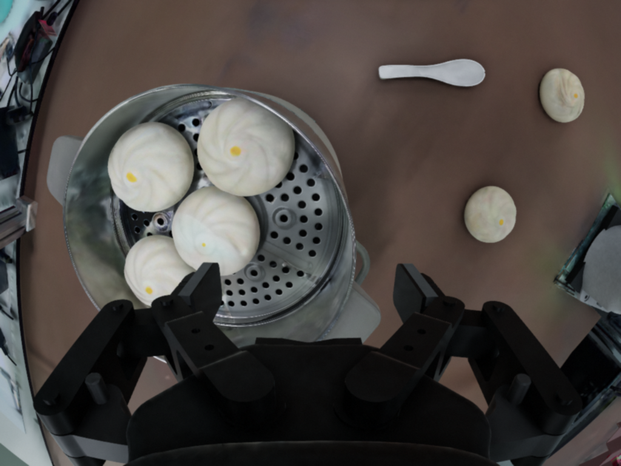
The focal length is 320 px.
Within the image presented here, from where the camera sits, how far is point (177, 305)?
101 millimetres

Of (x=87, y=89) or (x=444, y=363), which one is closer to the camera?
(x=444, y=363)

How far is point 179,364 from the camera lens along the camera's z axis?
0.08 metres

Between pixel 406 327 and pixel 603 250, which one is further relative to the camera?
pixel 603 250

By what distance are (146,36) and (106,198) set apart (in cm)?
24.4

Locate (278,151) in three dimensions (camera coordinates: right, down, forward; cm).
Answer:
(-2.4, -5.9, 22.6)

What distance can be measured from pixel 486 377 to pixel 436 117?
1.175ft

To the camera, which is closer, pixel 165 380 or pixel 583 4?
pixel 583 4

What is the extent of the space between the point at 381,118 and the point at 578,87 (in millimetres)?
303

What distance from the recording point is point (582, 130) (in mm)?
356

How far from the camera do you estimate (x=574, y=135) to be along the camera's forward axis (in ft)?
1.18

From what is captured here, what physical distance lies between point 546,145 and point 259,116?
0.42m

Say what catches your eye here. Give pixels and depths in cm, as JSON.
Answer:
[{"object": "white spoon", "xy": [453, 72], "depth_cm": 34.4}, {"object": "white bun", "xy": [153, 178], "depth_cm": 22.7}]

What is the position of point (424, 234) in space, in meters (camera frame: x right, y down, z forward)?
(0.161, 0.002, 0.428)

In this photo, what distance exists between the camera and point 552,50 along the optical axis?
317 mm

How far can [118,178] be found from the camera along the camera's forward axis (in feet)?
0.74

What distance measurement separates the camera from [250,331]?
0.32 meters

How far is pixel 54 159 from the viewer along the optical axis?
20.1cm
